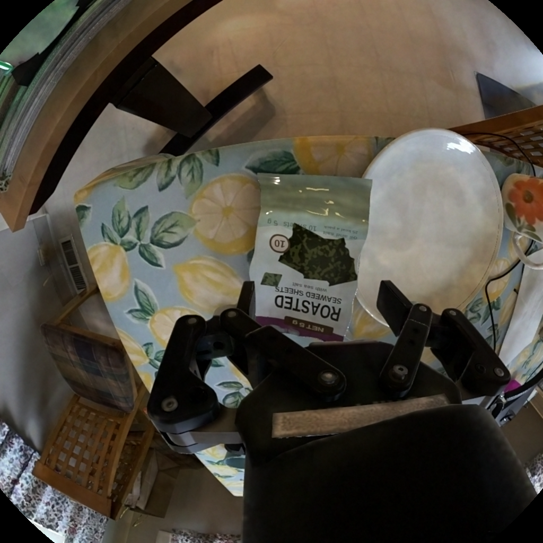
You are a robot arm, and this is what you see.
Camera distance of the packet @ (318, 247)? Measure in m.
=> Roughly 0.169 m
Estimate how far from the lens point (307, 199) is. Measure in m.
=> Roughly 0.165 m
Find the distance between the chair @ (83, 367) and the camera. Measure in m.
=> Roughly 0.689 m
Estimate the distance from the camera to point (83, 252). Measure in m.
=> Roughly 0.990 m
distance camera point (119, 279)
Measure in m.
=> Roughly 0.237 m
From the packet @ (318, 247), how far is the chair @ (83, 367)? Measure in m.
=> Roughly 1.015 m
